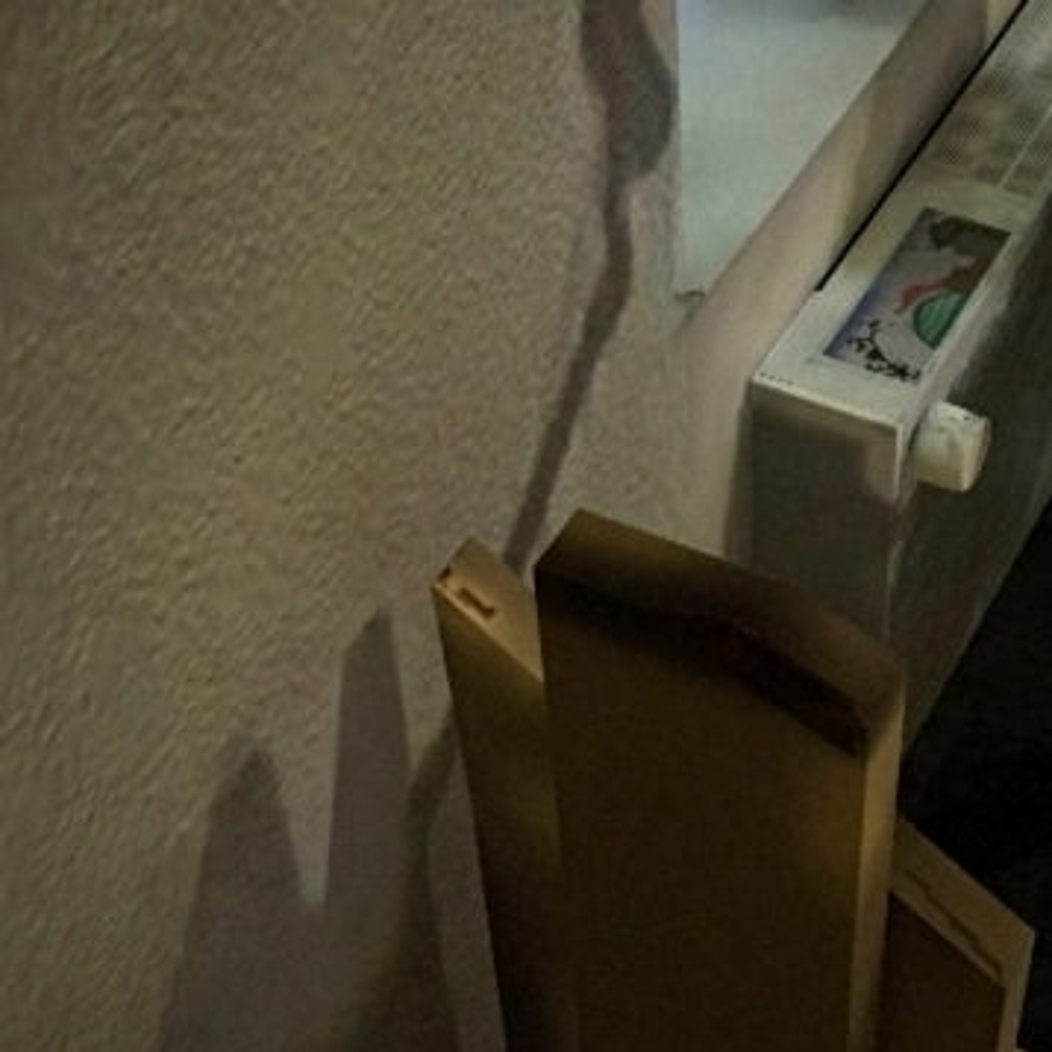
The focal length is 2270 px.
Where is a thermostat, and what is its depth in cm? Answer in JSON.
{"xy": [953, 430], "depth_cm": 168.4}
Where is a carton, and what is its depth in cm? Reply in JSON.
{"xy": [656, 712], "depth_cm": 111.2}
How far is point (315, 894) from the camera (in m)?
1.32
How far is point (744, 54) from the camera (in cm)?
169.1
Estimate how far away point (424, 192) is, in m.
1.16
